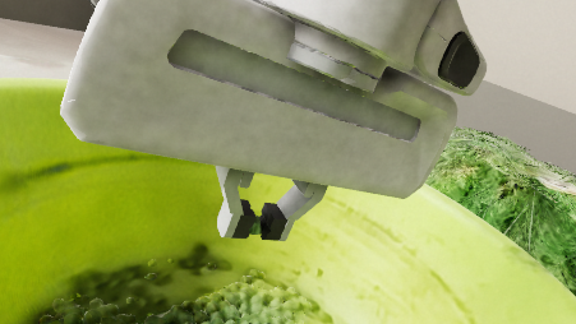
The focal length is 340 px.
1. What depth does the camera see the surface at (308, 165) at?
~177 millimetres
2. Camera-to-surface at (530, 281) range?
~260 millimetres
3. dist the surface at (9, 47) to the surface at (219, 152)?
~1333 millimetres
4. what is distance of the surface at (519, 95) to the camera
~1670 millimetres
